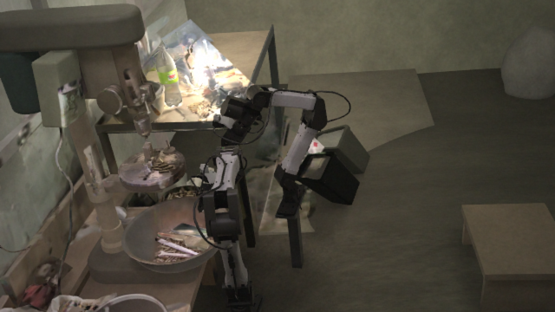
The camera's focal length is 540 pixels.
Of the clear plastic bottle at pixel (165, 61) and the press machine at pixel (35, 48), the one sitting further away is the clear plastic bottle.
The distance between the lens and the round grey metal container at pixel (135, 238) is 1.88 m.
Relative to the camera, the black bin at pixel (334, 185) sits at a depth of 2.41 m.
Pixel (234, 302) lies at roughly 1.59 m from the camera.
